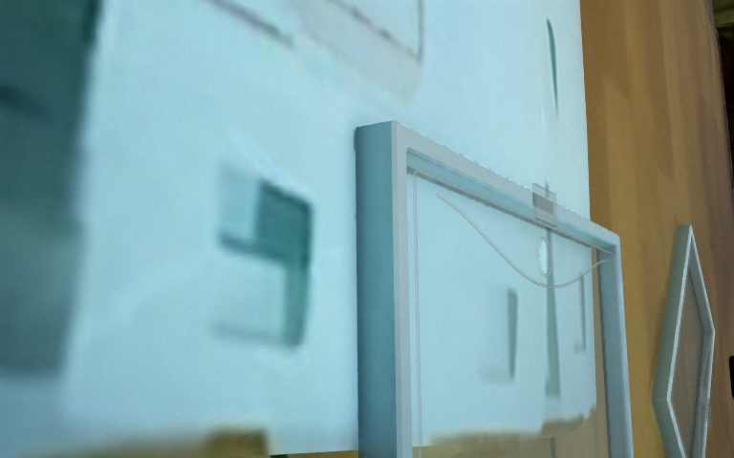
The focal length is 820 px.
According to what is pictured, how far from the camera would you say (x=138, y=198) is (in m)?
0.150

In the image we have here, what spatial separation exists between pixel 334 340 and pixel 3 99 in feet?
0.329

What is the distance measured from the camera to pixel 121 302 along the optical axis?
14.4 cm

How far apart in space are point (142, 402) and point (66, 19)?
0.068 meters

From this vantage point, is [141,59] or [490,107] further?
[490,107]

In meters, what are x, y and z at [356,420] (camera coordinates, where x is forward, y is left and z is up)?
(0.206, 0.003, -0.048)

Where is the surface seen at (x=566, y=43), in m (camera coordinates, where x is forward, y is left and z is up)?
(0.408, -0.099, 0.092)

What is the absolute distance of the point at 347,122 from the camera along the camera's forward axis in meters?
0.217

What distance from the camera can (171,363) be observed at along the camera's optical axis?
0.153 m

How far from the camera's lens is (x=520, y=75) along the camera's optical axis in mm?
342

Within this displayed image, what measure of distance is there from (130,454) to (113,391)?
12 millimetres

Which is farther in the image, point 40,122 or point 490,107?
point 490,107

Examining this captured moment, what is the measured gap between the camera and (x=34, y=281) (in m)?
0.129

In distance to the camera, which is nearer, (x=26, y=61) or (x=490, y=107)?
(x=26, y=61)

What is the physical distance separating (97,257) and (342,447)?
0.282 feet

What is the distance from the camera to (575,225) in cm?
34.6

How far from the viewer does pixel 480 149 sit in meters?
0.296

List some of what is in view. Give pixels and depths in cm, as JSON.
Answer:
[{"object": "clear framed panel", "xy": [519, 385], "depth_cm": 27.5}]
